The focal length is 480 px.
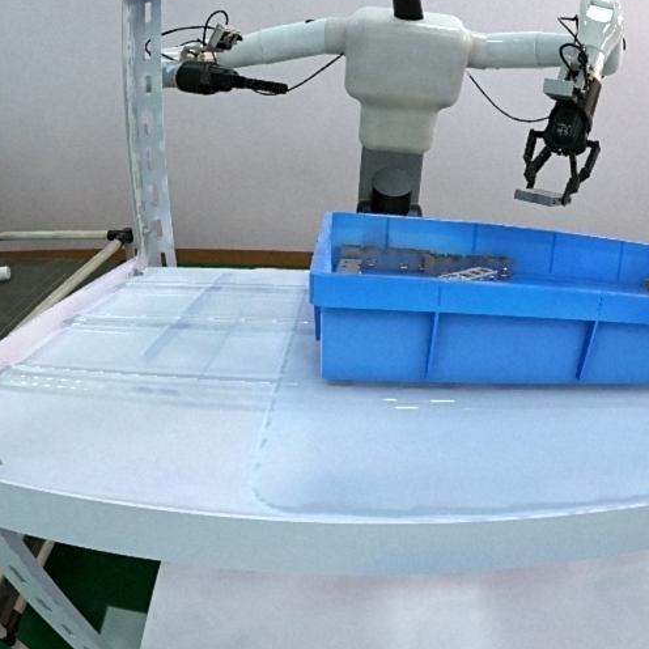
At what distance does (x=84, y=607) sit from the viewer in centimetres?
113.1

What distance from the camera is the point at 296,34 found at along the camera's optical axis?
3.360ft

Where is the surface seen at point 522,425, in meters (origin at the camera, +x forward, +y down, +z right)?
(0.292, 0.068, 0.131)

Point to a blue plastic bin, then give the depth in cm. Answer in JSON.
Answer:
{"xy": [590, 317], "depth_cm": 30.9}

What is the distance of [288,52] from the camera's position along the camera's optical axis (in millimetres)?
1055

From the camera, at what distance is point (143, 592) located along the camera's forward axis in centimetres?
120.5

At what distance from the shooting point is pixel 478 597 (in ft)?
1.920

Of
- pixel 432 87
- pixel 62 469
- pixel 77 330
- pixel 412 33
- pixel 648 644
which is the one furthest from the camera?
pixel 432 87

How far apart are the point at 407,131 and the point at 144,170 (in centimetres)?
80.5

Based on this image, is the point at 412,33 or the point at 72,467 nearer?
the point at 72,467

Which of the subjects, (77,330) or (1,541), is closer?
(1,541)

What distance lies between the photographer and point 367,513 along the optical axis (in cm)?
21.8

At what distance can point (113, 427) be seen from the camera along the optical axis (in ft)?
0.916

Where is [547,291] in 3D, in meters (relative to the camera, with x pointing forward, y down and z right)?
(0.303, -0.024, 0.153)

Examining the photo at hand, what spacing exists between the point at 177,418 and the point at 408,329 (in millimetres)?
167

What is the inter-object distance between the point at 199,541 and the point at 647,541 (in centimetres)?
22.1

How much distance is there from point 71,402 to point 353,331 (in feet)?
0.682

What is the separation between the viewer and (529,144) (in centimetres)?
68.8
